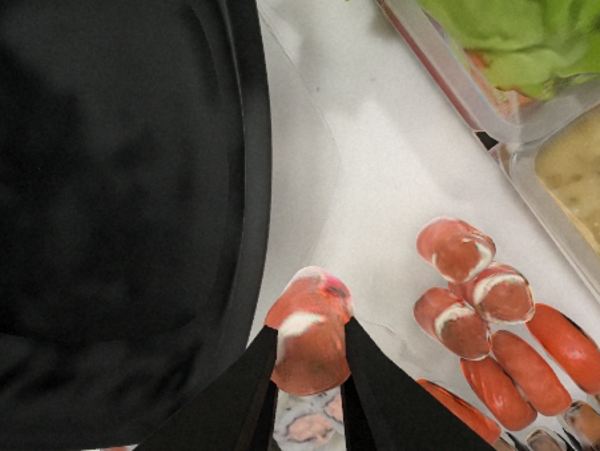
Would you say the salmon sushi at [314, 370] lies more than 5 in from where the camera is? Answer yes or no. no
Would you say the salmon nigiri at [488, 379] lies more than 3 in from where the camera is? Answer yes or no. yes
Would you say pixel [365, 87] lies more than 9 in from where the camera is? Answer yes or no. no
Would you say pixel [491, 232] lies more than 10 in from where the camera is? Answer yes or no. no
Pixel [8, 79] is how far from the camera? Maybe 7.2 in.
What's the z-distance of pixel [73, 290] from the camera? 8.1 in from the camera.
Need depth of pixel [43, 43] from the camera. It's roughly 7.0 in from the lens.
